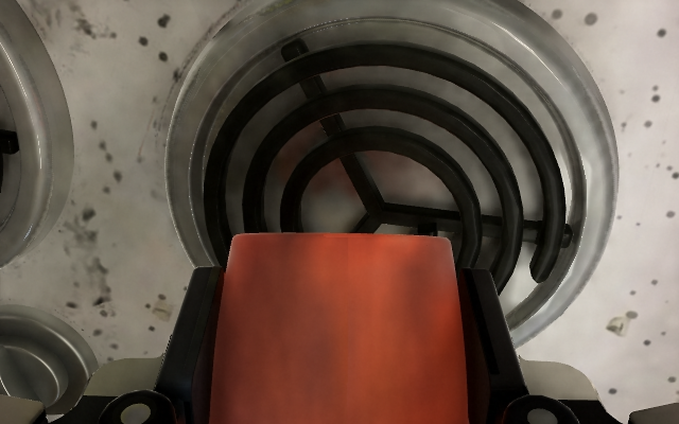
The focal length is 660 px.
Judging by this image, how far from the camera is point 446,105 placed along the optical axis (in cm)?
16.9

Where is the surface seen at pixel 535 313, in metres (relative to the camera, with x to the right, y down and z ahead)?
(0.060, 0.031, 0.201)

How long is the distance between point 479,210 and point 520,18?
5.1 centimetres

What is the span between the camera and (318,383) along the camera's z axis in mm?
116

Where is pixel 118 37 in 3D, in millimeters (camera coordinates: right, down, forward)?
(-64, -50, 190)

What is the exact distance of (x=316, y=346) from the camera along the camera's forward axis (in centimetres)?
11.7

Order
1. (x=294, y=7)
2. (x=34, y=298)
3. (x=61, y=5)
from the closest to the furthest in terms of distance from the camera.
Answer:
(x=294, y=7), (x=61, y=5), (x=34, y=298)

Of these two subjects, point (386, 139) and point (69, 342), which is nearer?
point (386, 139)

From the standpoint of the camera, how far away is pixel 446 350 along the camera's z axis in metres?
0.126

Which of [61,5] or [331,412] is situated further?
[61,5]

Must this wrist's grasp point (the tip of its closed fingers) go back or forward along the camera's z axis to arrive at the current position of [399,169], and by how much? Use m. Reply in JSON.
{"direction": "forward", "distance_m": 0.038}

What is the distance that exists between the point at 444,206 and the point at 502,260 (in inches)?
0.90

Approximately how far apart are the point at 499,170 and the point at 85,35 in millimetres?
124

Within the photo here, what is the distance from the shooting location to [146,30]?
0.188m

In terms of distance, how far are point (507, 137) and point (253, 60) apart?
0.236 feet

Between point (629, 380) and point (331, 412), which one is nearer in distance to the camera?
point (331, 412)

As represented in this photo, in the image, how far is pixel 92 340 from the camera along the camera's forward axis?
0.830 feet

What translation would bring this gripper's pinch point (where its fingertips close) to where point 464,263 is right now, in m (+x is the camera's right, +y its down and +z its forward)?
(0.036, -0.005, 0.037)

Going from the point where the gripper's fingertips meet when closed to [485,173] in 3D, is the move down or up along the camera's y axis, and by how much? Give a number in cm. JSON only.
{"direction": "up", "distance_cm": 3.1}

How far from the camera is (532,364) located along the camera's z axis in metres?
0.120

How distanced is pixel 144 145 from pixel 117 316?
7.4 cm

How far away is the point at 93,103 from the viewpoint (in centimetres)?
20.2

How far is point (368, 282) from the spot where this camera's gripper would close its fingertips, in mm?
34

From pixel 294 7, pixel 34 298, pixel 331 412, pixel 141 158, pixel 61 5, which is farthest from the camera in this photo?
pixel 34 298

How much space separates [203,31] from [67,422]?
0.115 metres

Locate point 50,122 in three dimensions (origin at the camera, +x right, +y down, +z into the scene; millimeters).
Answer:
(-87, -27, 198)

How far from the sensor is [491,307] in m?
0.130
